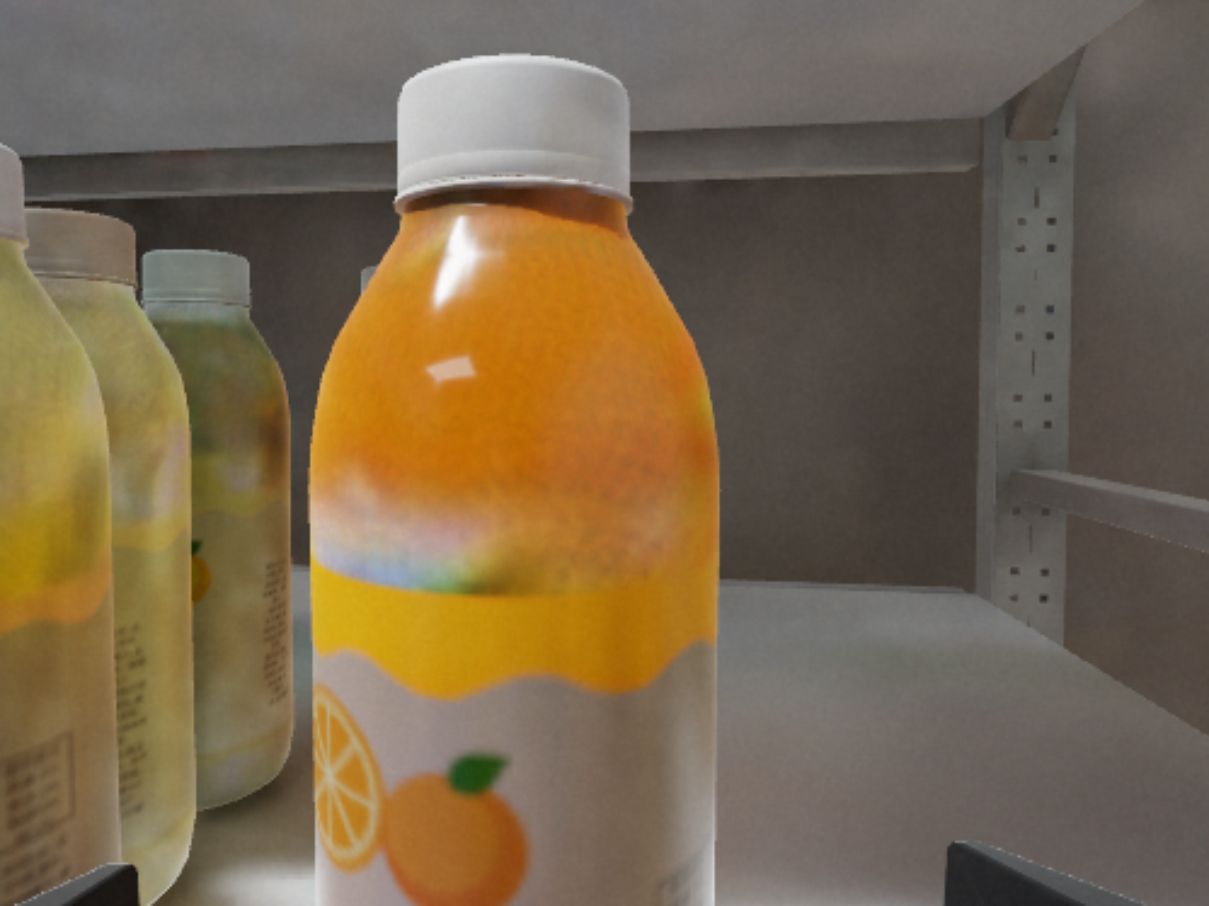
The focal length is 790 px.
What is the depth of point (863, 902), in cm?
23.4
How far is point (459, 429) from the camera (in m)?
0.102
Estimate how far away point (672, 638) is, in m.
0.110
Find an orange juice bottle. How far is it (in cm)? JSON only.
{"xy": [502, 468], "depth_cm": 10.1}
